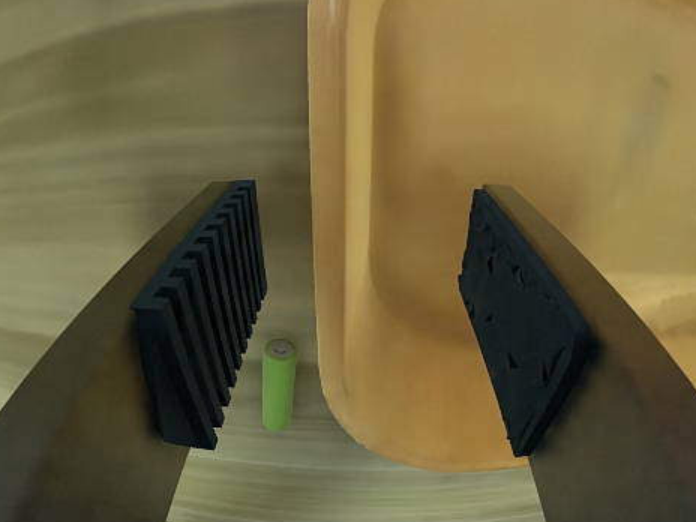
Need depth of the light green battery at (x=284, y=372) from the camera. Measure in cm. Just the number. 16
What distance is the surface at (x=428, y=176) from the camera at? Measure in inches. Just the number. 5
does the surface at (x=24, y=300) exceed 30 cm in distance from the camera No
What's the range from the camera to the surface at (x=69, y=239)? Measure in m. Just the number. 0.14
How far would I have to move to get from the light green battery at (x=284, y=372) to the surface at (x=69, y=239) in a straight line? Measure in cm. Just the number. 11
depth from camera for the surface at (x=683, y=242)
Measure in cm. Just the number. 13
